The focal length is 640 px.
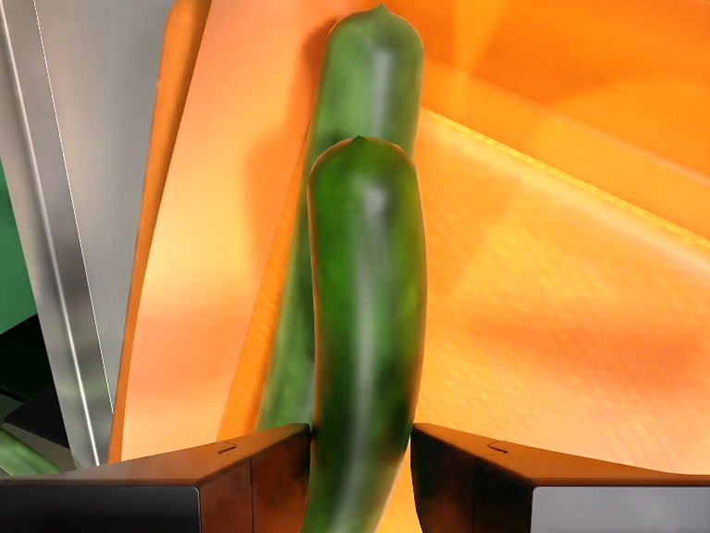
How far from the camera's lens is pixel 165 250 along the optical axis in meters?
0.164

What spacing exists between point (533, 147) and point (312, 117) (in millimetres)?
47

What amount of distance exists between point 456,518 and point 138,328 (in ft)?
0.362

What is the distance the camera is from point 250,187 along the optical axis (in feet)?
0.515

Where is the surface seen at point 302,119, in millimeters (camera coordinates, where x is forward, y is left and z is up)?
(148, 12, 34)

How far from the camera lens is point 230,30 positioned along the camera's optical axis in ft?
0.432

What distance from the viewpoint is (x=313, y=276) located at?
0.115 meters

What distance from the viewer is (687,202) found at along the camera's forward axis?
0.128m

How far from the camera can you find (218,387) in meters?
0.200

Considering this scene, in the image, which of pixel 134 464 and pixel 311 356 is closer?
pixel 134 464

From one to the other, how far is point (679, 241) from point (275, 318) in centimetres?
10.3

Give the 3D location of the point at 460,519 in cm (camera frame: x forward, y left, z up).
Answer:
(10.1, -1.7, -4.0)

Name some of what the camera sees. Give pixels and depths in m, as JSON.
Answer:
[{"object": "thin cucumber", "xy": [356, 417], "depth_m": 0.127}]

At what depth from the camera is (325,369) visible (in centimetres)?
12.4

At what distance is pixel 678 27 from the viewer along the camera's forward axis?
3.97 inches

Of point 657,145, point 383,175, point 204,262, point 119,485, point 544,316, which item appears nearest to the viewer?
point 119,485

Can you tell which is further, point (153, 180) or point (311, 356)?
point (153, 180)

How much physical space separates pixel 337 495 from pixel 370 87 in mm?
90
